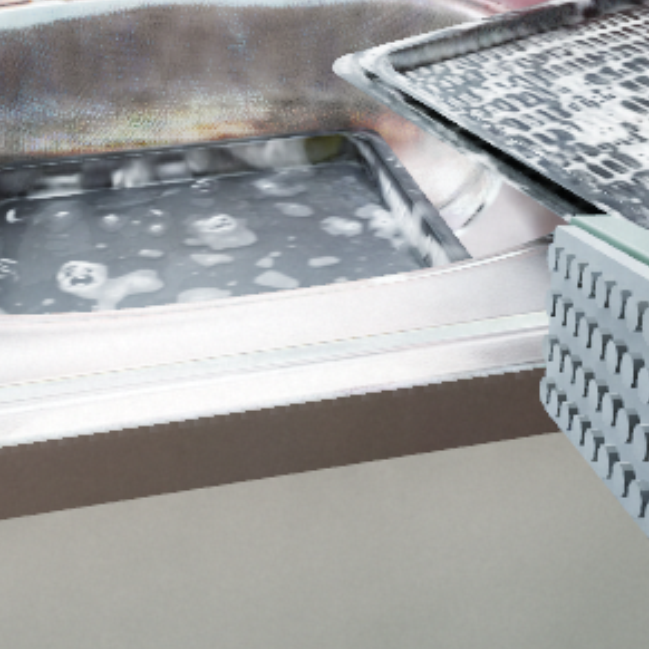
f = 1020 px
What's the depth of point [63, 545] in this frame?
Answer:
~41.5 cm
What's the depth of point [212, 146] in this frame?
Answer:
~66.7 cm
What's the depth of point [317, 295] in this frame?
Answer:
~39.9 cm
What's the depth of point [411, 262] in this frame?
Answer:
~58.5 cm
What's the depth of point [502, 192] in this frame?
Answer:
~62.7 cm
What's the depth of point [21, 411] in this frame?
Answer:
~32.6 cm
